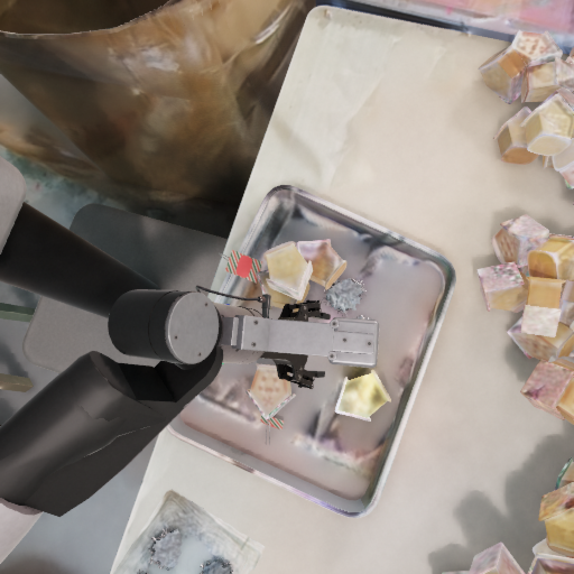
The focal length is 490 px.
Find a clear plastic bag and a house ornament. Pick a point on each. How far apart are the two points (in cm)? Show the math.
Clear plastic bag: pixel (191, 520), depth ≈ 73.6 cm
House ornament: pixel (279, 390), depth ≈ 72.3 cm
Difference in the image plane ≈ 23.8 cm
Depth difference = 73.6 − 72.3 = 1.3 cm
Distance = √(difference in the image plane² + depth difference²) = √(23.8² + 1.3²) = 23.8 cm
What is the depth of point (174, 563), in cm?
71.9
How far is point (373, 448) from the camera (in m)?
0.73
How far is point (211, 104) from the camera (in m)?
1.03
